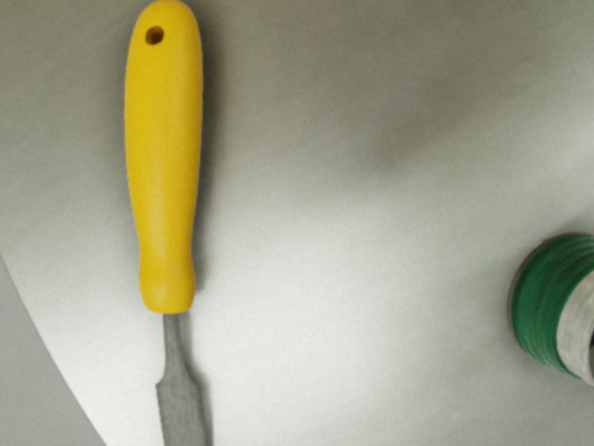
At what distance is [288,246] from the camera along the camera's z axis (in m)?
0.18

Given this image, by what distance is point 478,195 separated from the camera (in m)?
0.18

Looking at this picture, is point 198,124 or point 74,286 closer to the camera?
point 198,124

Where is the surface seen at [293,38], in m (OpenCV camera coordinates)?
(-0.002, -0.069, 0.174)

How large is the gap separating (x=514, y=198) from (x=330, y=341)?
9.1 cm

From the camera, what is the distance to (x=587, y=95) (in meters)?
0.17

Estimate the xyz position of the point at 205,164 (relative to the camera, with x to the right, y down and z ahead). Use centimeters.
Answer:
(-3.5, -2.2, 18.2)

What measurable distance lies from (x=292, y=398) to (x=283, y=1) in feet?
0.52

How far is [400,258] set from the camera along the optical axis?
0.18 meters

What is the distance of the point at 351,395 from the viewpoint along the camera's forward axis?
7.43 inches

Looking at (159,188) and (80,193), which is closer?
(159,188)

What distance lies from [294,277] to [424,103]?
0.270ft

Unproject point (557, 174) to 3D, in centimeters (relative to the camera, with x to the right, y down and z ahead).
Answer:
(10.3, -1.8, 17.3)

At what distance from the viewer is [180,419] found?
0.606 feet

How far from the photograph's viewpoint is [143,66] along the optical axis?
15.4 centimetres

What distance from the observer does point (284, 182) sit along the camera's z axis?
181 millimetres

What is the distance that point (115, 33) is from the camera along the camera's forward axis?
17.9 centimetres

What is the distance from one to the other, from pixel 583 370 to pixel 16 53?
0.25 metres

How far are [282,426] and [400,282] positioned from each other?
79 mm

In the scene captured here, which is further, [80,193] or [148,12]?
[80,193]
